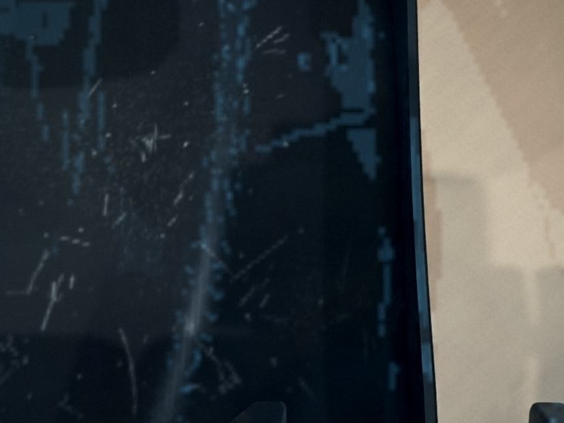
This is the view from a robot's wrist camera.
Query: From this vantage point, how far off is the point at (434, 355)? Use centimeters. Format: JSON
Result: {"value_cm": 42.7}
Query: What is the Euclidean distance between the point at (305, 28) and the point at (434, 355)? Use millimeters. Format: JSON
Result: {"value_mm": 288}
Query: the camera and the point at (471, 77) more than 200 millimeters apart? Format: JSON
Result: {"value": true}
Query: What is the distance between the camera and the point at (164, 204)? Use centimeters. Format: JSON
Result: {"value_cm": 16.4}
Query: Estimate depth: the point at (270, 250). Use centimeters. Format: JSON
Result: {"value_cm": 15.5}
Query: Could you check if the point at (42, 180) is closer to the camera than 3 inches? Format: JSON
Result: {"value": false}
